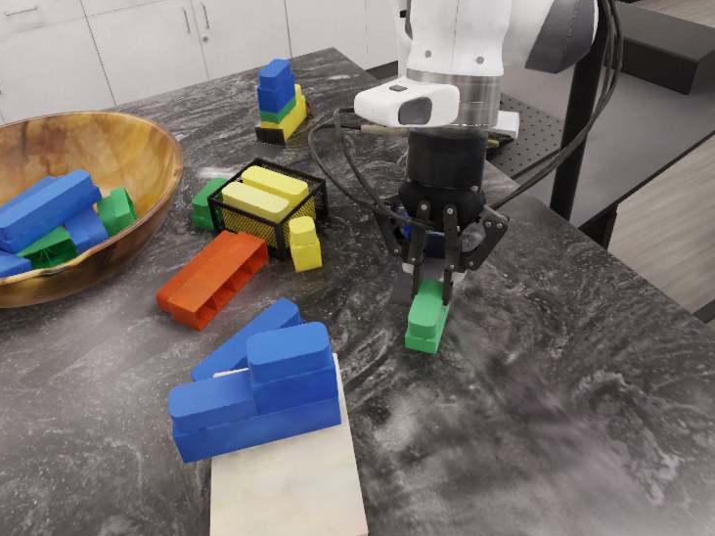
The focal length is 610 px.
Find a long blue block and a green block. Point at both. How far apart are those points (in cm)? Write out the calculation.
Long blue block: pixel (67, 201), depth ≈ 75.2 cm
Green block: pixel (427, 320), depth ≈ 58.8 cm
Difference across the image ≈ 44.4 cm
Depth difference = 75.2 - 58.8 = 16.4 cm
Total distance = sqrt(difference across the image^2 + depth difference^2) = sqrt(44.4^2 + 16.4^2) = 47.3 cm
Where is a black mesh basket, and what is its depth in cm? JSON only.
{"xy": [281, 233], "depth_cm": 71.2}
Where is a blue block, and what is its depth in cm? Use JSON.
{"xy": [229, 403], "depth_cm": 45.1}
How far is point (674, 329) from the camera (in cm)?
63.7
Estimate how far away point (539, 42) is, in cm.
57.7
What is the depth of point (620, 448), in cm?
53.6
